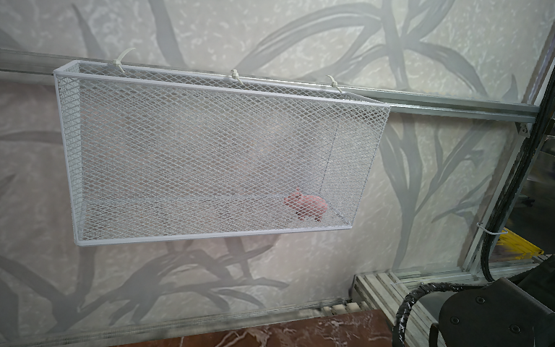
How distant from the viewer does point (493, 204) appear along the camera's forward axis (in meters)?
0.685

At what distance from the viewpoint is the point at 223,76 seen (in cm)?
40.0

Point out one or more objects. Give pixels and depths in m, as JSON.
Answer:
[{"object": "white mesh basket", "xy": [78, 170], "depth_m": 0.365}]

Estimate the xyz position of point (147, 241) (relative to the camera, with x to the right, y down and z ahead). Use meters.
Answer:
(-0.145, 0.076, 0.362)

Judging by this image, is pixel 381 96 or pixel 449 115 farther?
pixel 449 115

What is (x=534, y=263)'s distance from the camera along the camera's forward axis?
844 millimetres

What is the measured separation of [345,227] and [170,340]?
302 mm

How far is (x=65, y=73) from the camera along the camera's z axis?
265mm

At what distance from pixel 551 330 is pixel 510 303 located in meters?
0.035

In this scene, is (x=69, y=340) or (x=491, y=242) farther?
(x=491, y=242)

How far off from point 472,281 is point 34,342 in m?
0.822

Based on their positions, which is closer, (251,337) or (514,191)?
(251,337)

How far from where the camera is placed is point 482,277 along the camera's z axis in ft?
2.408

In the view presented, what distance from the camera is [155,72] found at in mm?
371

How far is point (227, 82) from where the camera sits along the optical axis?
404 millimetres

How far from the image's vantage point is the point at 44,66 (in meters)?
0.343

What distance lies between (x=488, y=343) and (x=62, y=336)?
575 mm

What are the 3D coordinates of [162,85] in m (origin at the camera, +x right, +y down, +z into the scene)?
(-0.103, -0.078, 0.290)
